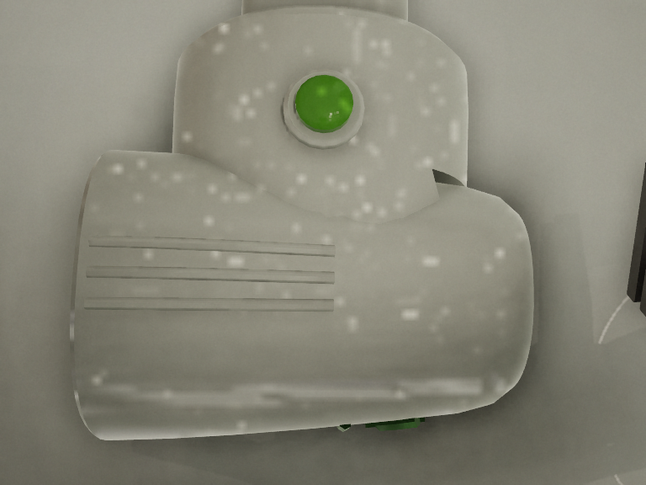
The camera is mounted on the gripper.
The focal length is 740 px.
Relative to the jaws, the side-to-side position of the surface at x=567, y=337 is 42 millimetres right.
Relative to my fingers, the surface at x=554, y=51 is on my right.
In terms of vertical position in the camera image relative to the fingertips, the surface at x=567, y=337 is further down.
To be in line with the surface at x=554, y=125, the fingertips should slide 42 millimetres right.
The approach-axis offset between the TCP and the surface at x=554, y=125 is 25 millimetres.
